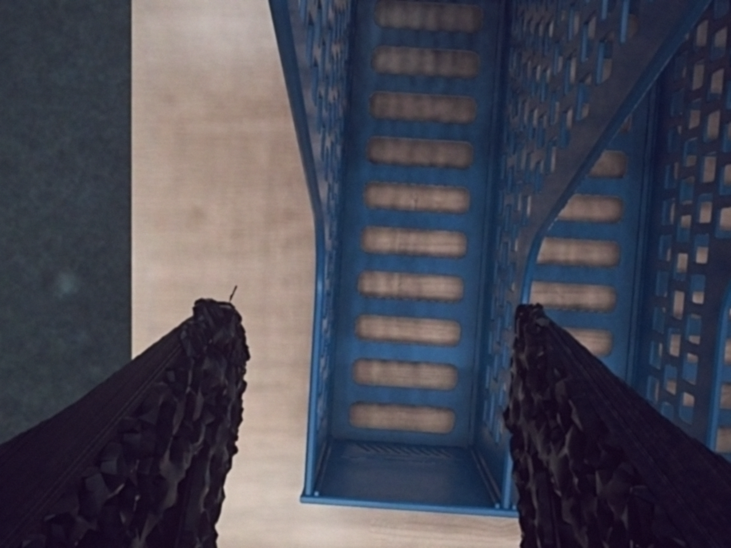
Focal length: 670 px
To line up with the blue plastic file rack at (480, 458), the gripper must shift right.
In the left-right direction, the spot at (705, 398) is displaced from the claw by 136 mm to the right.
Right now, the spot at (235, 233) is 277 mm from the gripper tips.
Looking down the gripper's axis, the fingertips are behind the blue plastic file rack by 137 mm.
The gripper's remaining advance to be level with the spot at (354, 479) is 108 mm.
The side of the gripper that the spot at (354, 479) is on is the left.
